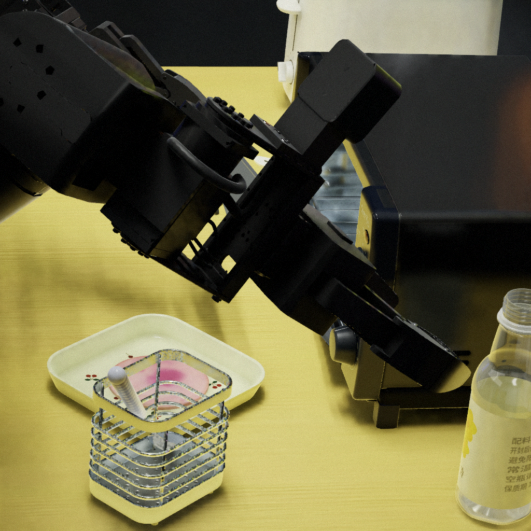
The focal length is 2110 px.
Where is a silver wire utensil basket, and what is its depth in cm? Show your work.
Pixel: (153, 475)
Edge pixels: (151, 524), (165, 349)
Apparent size = sqrt((165 - 151)^2 + (524 - 349)^2) = 176 px
Physical size ≈ 14.5 cm
Depth = focal length * physical size / apparent size = 2110 * 14.5 / 176 = 173.8 cm
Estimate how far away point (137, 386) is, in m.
1.839
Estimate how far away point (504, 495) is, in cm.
168.9
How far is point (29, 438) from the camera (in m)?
1.765
